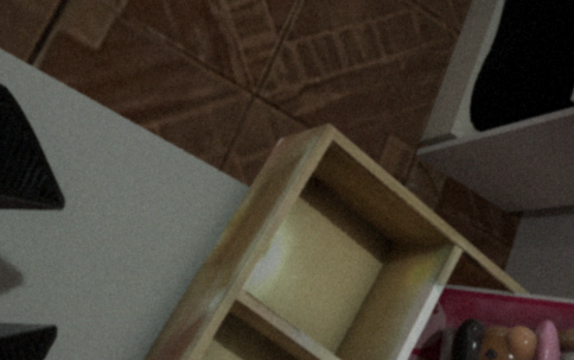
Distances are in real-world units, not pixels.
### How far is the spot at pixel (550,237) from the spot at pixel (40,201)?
1.52 metres.

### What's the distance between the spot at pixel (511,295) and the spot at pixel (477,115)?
1.23 metres.

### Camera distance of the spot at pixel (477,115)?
1.48 metres.

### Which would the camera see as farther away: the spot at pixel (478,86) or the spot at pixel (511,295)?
The spot at pixel (478,86).

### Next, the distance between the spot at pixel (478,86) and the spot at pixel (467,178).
0.20 metres.

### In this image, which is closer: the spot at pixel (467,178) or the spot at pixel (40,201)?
The spot at pixel (40,201).

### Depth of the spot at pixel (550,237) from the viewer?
1.56 metres.

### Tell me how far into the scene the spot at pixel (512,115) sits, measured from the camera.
1.44 metres.

